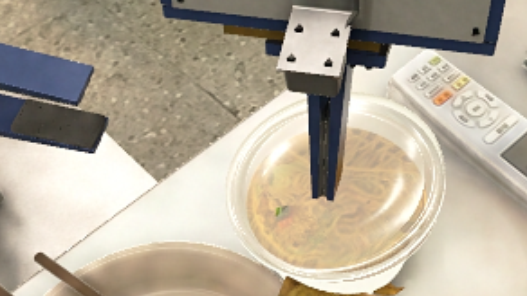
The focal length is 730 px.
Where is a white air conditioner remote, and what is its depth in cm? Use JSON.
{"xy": [482, 138], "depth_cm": 50.2}
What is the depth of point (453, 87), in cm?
52.2
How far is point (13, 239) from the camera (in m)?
1.021
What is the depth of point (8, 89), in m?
0.401
